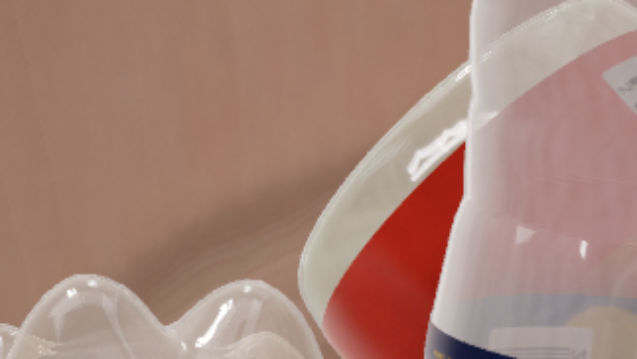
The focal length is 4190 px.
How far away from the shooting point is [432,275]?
0.540 meters

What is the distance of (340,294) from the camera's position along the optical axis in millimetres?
551

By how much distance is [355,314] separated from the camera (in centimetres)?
55.0

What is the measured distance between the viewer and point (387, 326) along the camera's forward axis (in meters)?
0.547

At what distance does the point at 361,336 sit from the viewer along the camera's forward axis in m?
0.552

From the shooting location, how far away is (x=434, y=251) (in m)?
0.539

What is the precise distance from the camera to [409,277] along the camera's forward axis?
0.542m

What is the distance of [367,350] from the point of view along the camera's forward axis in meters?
0.553
